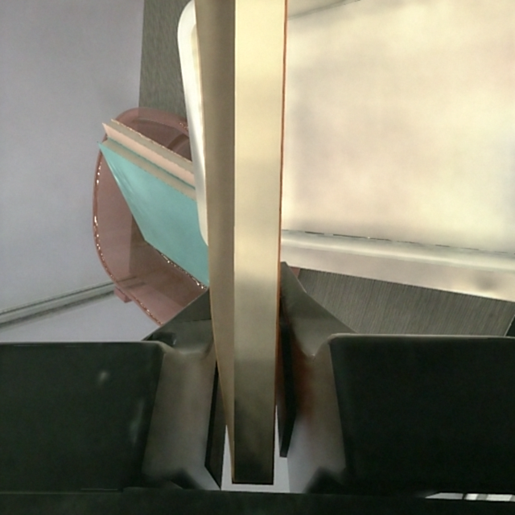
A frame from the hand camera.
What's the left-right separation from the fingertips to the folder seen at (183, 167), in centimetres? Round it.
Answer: left: 11 centimetres
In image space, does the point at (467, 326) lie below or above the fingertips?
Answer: below
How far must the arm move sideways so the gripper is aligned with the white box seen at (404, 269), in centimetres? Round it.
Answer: right: 9 centimetres
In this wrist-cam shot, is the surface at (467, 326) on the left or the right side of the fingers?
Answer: right
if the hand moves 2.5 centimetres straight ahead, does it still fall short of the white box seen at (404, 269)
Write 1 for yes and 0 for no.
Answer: 1
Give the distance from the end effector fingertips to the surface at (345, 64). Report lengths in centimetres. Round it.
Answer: around 18 centimetres
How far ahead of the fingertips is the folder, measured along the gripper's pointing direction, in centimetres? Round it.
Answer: around 31 centimetres
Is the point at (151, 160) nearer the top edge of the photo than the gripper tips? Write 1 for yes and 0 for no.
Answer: 1
